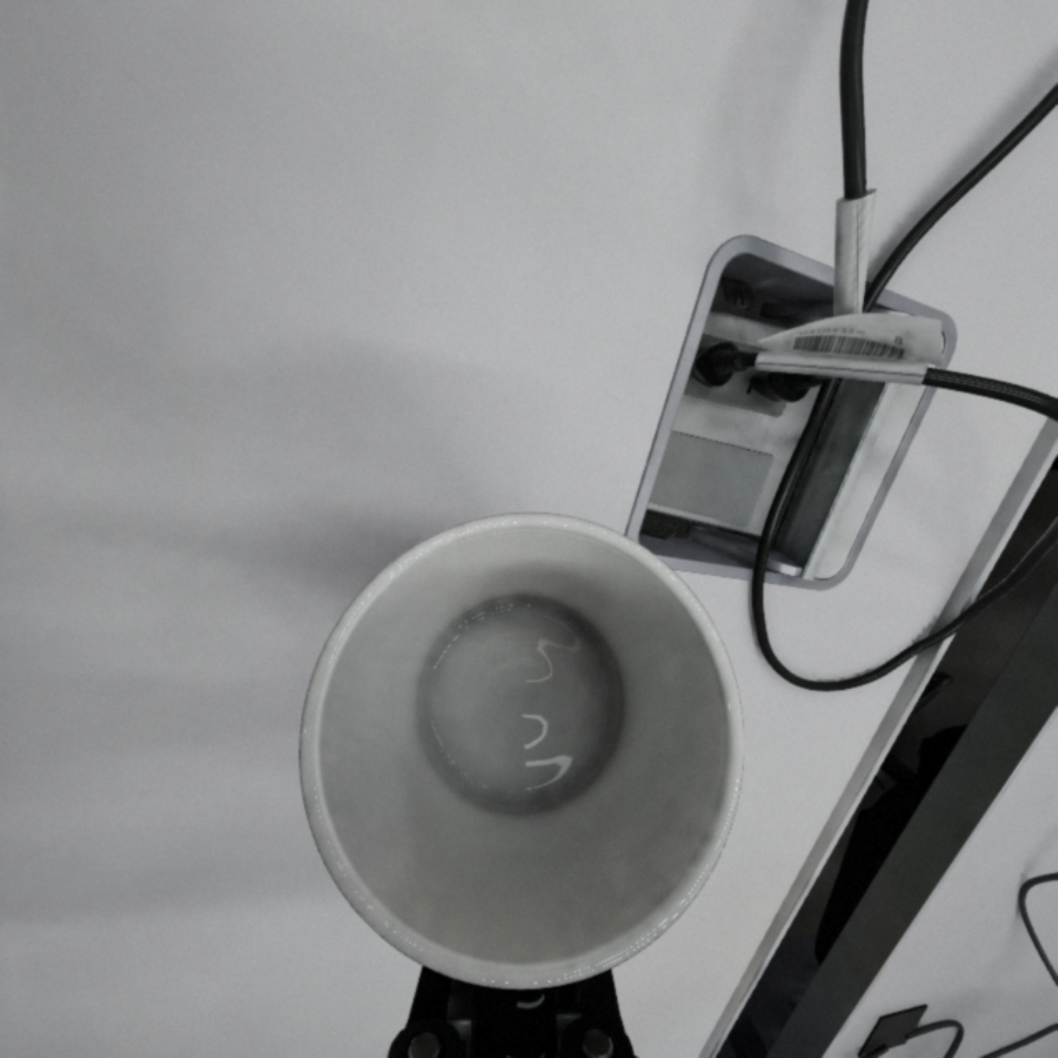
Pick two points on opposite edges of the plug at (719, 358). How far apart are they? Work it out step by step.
Real span ≈ 2.2 cm
Edge pixels: (719, 343), (719, 387)
Apparent span = 387 - 343 = 44 px
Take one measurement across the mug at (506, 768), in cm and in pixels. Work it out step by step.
Real span ≈ 8.2 cm
Edge pixels: (369, 926), (676, 574)
Apparent span = √((676 - 369)² + (926 - 574)²) = 467 px
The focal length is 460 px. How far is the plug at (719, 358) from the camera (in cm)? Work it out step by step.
Distance from the camera = focal length × real span / apparent span = 460 × 2.2 / 44 = 23.0 cm
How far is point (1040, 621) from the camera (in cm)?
38.3
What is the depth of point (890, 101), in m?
0.200
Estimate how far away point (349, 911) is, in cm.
29.0
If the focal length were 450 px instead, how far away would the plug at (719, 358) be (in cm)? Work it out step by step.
Distance from the camera = focal length × real span / apparent span = 450 × 2.2 / 44 = 22.5 cm
